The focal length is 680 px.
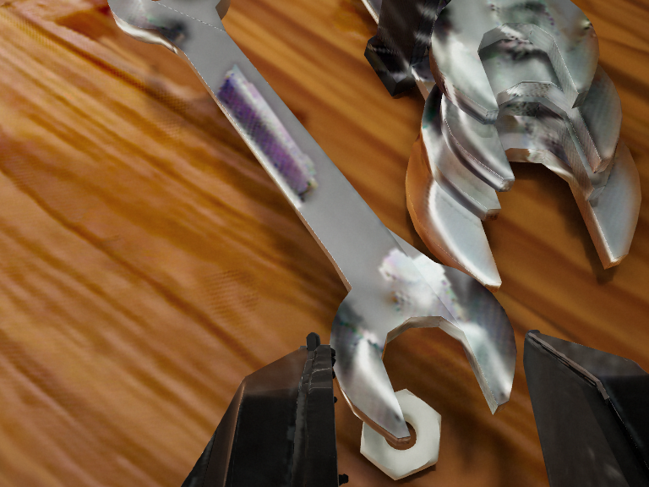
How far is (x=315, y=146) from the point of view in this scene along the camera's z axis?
130 millimetres

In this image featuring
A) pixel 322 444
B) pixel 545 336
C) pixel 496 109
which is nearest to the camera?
pixel 322 444

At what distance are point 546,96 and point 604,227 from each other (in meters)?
0.031

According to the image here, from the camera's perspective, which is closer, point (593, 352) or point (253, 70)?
point (593, 352)

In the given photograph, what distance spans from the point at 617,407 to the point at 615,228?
84mm

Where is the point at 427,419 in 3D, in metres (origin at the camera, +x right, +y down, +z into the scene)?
(0.020, 0.035, 0.135)

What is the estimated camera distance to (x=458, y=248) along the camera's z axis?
0.479ft

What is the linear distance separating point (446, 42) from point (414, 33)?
22mm

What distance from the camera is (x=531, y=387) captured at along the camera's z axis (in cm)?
10.1

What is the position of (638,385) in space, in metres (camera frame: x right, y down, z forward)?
(0.034, 0.016, 0.074)

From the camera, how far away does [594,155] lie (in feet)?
0.451

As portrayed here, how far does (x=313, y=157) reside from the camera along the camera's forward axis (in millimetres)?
129

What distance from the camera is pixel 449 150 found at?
14.7 cm

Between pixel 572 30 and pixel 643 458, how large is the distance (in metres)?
0.100

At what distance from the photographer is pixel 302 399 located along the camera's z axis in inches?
3.03

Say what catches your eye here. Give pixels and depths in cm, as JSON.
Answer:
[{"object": "white nut", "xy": [427, 454], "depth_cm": 13.3}]

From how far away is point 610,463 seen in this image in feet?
0.222

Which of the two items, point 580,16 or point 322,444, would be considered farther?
point 580,16
